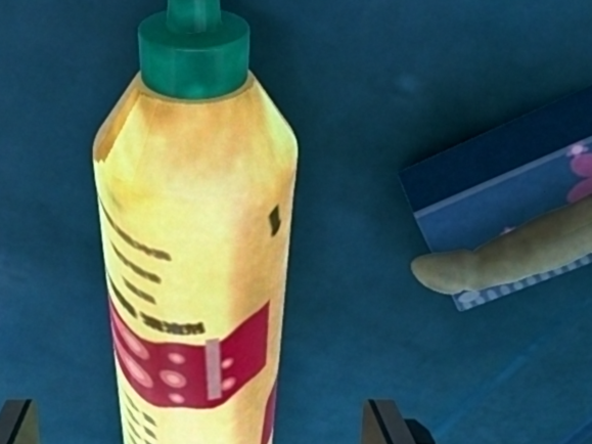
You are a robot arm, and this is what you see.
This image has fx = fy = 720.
For this image, determine the depth of the yellow bottle at (225, 260). Answer in inches. Return JSON.
=> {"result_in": 7.7}
Am I closer to the surface at (542, 152) or to the surface at (360, 277)? Return JSON.
=> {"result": "surface at (360, 277)"}
Where's the long beige stick relative to you, gripper frame, all three ways? Answer in inches. Return JSON. Use signs: + is right and down and forward.
=> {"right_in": 3.9, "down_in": -1.4, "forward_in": 1.5}
Euclidean distance, fingertips → the surface at (4, 289)? Answer in inches. Return JSON.
=> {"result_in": 4.5}
Sideways, where's the yellow bottle at (225, 260) compared to the fingertips? Answer in inches. Return JSON. Use signs: + is right.
=> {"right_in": 0.3}
In the wrist-mounted camera's picture, how far above or below the tool's aim does the yellow bottle at (225, 260) appear? Answer in inches. Return JSON. Positive means down.
=> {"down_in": -1.6}
